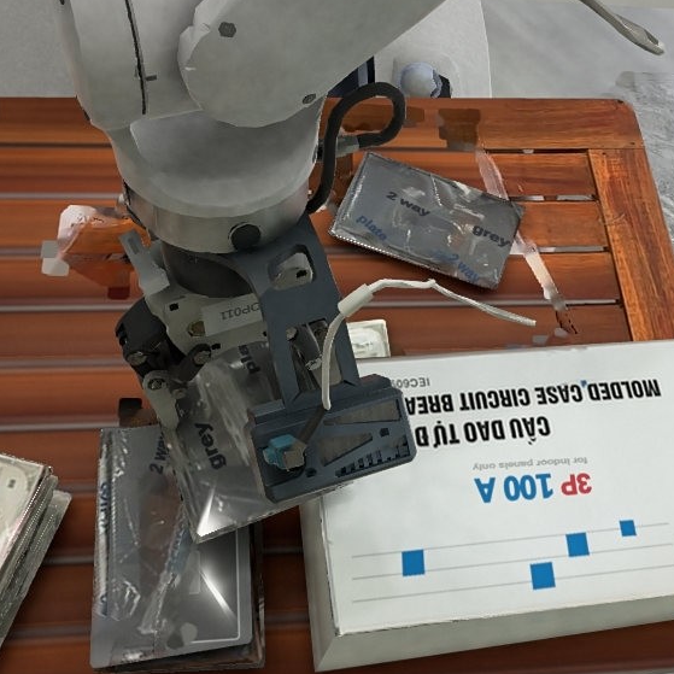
How far into the scene is the point at (270, 474), counting from the camera? Report lengths in cm.
Answer:
approximately 40 cm
Give me the range from the camera to the white circuit breaker box near (633, 445). Report lengths in cm.
Answer:
approximately 57 cm
Give the 3D distance separating the point at (561, 355) and the white circuit breaker box near (633, 445). Report lengths in cm.
Answer:
approximately 7 cm
Distance from the point at (340, 396) to the point at (209, 396)? Report lengths in cm.
Answer:
approximately 15 cm
How far does the camera sit from the point at (209, 396)? Report lengths in cm.
Answer:
approximately 54 cm
